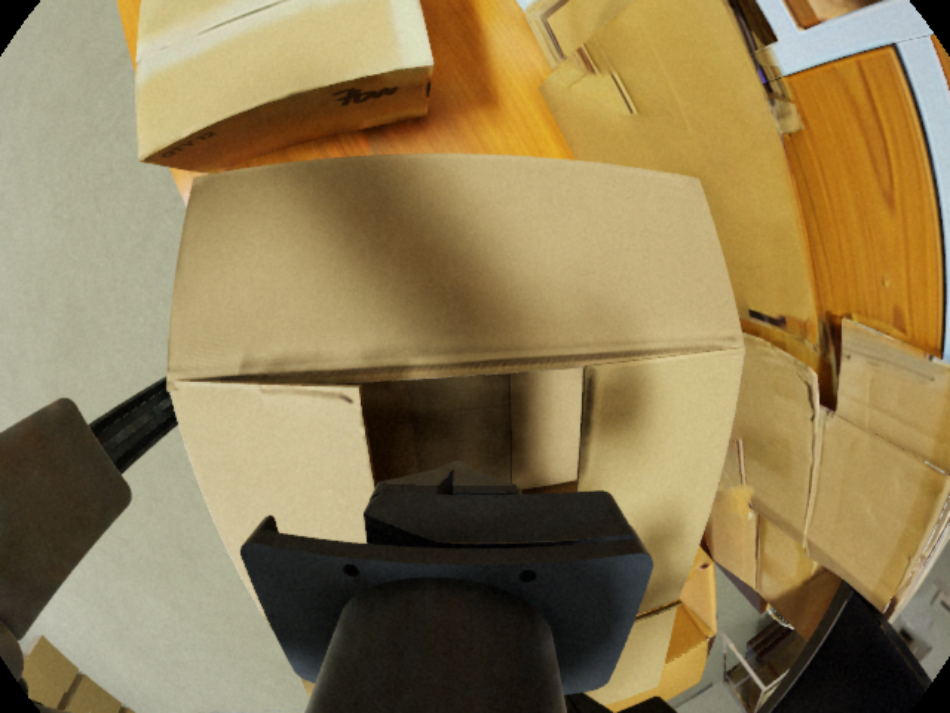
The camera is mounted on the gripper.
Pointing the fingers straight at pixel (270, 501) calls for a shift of 11.5 centimeters left and 3.5 centimeters down.
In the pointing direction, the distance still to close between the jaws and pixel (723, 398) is 7.2 centimeters.
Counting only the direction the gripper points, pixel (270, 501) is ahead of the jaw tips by 1.3 centimeters.
